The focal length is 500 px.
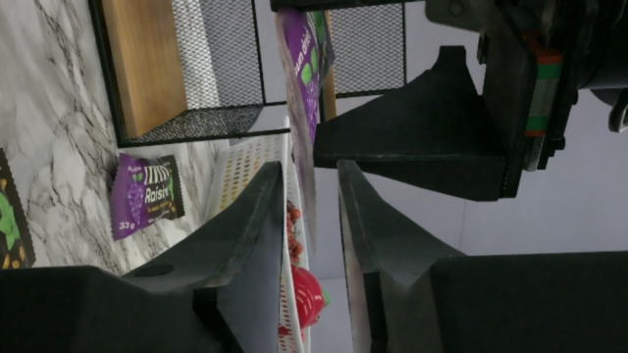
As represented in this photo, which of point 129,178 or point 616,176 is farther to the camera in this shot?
point 616,176

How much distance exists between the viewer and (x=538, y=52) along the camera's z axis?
16.1 cm

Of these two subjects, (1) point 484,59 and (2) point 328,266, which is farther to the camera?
(2) point 328,266

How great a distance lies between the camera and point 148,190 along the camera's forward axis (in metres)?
0.408

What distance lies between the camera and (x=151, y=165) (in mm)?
415

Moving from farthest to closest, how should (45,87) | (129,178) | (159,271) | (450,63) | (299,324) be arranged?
(299,324), (129,178), (45,87), (450,63), (159,271)

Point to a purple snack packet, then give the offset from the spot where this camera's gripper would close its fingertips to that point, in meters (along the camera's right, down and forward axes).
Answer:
(308, 69), offset (0.000, -0.024, -0.002)

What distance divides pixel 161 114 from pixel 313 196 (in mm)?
337

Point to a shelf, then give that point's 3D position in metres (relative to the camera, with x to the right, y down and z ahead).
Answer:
(145, 94), at (-0.137, -0.067, 0.407)

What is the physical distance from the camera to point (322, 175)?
88.3 cm

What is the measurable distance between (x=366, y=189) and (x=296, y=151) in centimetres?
4.9

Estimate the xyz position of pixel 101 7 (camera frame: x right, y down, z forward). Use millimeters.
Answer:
(-160, -127, 377)

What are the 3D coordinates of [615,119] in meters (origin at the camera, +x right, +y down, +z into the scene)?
(0.150, -0.028, 0.249)

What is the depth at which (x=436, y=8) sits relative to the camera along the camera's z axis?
28.8 cm

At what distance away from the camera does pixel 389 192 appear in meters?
0.909

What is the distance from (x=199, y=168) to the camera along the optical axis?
2.053ft

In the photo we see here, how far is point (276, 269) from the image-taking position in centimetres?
12.6

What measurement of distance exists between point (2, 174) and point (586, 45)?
25.5cm

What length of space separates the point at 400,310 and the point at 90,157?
33.3cm
